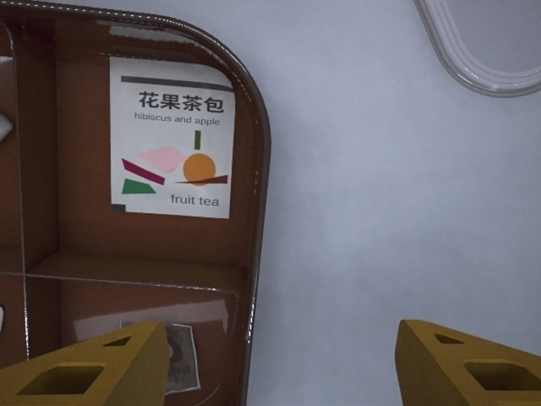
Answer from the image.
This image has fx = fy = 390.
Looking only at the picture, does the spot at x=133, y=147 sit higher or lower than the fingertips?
Higher
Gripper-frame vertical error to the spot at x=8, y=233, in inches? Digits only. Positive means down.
2
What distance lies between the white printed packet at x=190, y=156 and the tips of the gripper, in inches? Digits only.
6
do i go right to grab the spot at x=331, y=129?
Yes
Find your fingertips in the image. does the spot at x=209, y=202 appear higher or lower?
Higher
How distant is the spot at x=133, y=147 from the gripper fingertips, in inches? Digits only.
6
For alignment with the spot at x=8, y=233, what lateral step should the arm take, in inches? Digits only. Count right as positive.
-6
